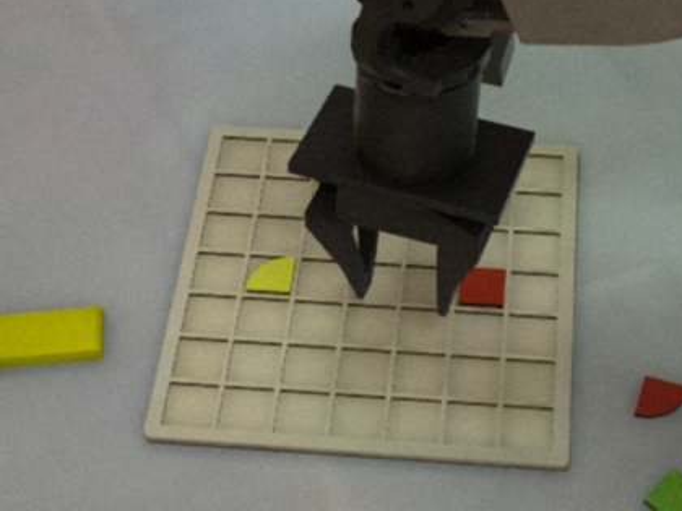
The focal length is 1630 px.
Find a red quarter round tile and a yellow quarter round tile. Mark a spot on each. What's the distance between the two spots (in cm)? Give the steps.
Red quarter round tile: at (653, 406), depth ≈ 85.0 cm
Yellow quarter round tile: at (275, 271), depth ≈ 90.4 cm
Difference across the image ≈ 21.4 cm
Depth difference = 90.4 - 85.0 = 5.4 cm
Total distance = √(difference across the image² + depth difference²) = √(21.4² + 5.4²) = 22.1 cm
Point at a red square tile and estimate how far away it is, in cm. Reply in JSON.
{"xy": [487, 279], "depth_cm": 90.0}
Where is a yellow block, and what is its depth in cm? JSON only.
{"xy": [41, 346], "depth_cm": 87.0}
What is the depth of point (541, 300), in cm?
89.5
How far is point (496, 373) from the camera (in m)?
0.865
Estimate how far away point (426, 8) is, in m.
0.667
